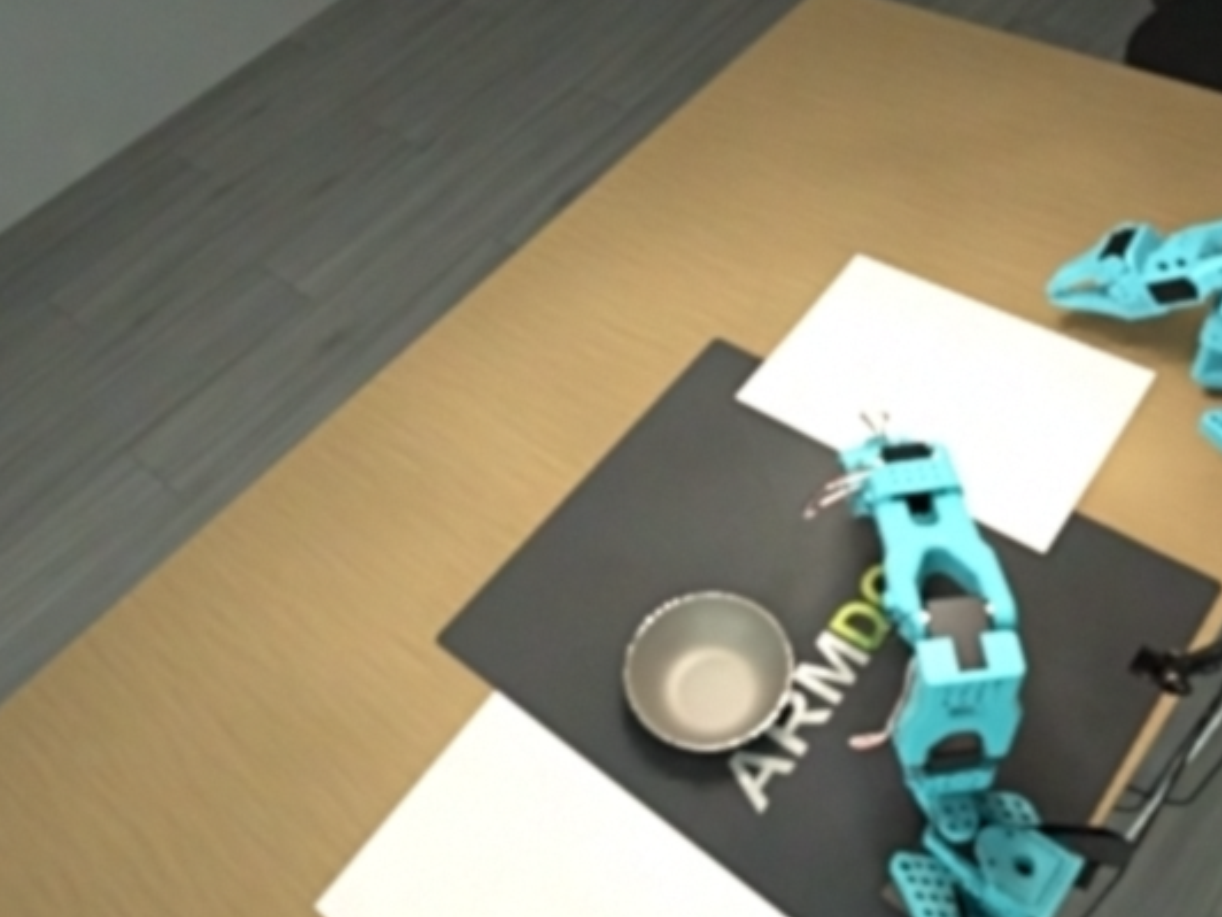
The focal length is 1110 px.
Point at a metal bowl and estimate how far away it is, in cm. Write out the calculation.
Position in the image: (724, 681)
Opposite edges: (650, 730), (766, 613)
Span in pixels = √((766 - 650)² + (730 - 613)²) = 165 px
True span ≈ 12.1 cm
Distance = focal length · true span / span in pixels = 1110 · 12.1 / 165 = 81.4 cm
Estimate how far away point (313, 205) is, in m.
2.509
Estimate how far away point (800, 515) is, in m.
0.917
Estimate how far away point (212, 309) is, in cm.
234.8
